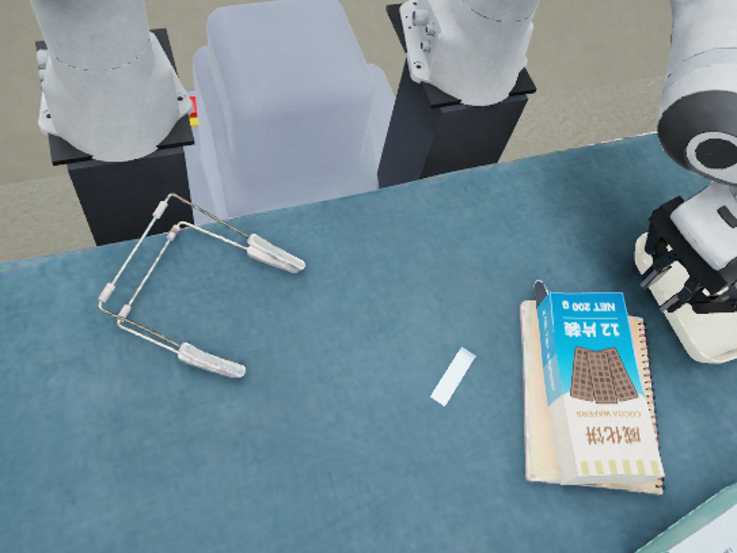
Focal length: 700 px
**Question:** What's the camera's distance to the beige spiral notebook seen at (x=540, y=446)? (Unit: m)
**Answer:** That's 0.765 m.

**Question:** So how far away from us is the white strip seen at (x=458, y=370) in this picture? (Unit: m)
**Answer:** I'd say 0.801 m.

**Question:** Do you think the surface at (x=733, y=166) or the surface at (x=29, y=265) is closer to the camera?
**Answer:** The surface at (x=733, y=166), I think.

